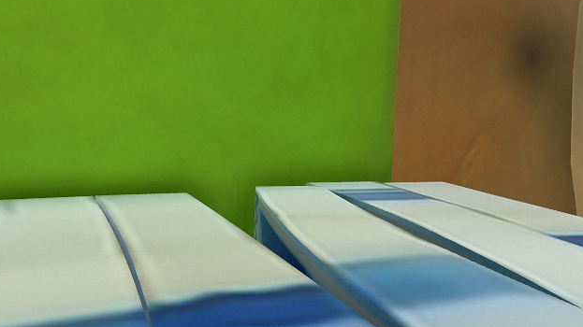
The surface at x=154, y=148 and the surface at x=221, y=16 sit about 4.2 centimeters from each other.
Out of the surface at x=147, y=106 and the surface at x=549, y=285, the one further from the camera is the surface at x=147, y=106.
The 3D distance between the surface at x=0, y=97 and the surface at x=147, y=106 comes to 3.4 centimeters.
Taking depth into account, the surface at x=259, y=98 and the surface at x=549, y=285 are 9.7 centimeters apart.
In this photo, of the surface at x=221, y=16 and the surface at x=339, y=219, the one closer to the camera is the surface at x=339, y=219.
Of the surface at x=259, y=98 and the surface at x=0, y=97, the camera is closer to the surface at x=0, y=97.
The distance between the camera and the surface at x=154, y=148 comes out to 12.9 centimeters.
